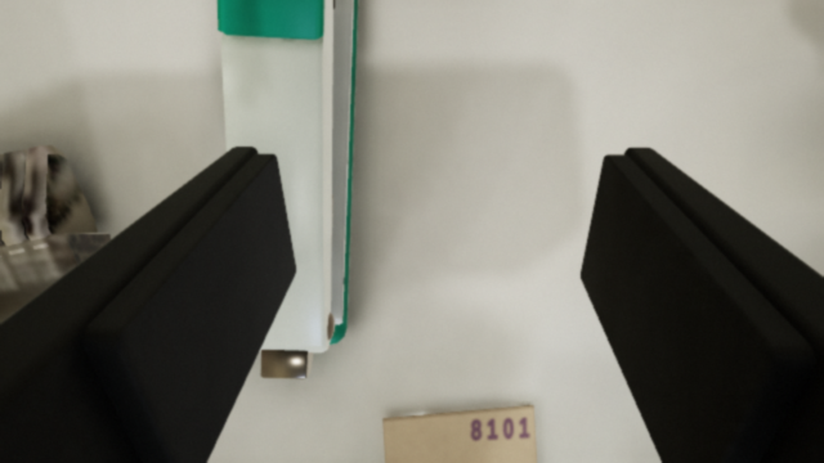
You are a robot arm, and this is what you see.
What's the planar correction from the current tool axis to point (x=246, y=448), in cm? 5.3 cm to the left, then 8.6 cm down
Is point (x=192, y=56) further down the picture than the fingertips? No
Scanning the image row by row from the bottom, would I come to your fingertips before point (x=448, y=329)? No
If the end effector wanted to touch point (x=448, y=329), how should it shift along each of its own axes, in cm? 0.5 cm to the right, then 5.9 cm down, then 3.9 cm forward
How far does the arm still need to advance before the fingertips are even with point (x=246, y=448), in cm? 1.5 cm
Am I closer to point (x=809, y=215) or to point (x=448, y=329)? Point (x=448, y=329)
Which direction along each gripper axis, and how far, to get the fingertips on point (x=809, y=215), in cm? 11.8 cm to the right, then 3.4 cm down, then 7.0 cm forward
